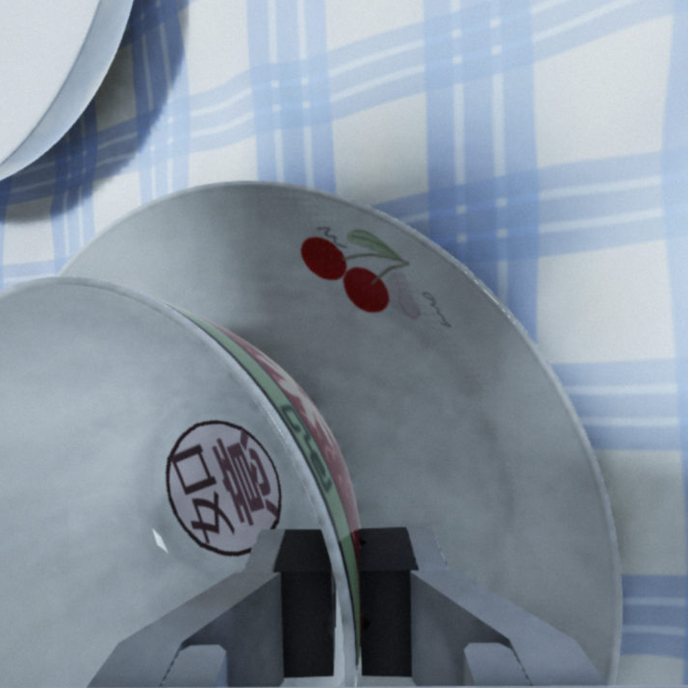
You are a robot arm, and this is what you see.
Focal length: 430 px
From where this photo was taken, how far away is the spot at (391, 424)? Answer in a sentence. It's about 0.126 m away.
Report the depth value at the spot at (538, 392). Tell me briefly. Close to 0.091 m.
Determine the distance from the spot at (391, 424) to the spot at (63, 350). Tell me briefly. Close to 0.090 m.
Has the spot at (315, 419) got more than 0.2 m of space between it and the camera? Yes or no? No
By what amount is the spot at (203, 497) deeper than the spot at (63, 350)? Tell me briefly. 0.023 m farther.
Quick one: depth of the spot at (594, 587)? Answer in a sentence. I'd say 0.089 m.
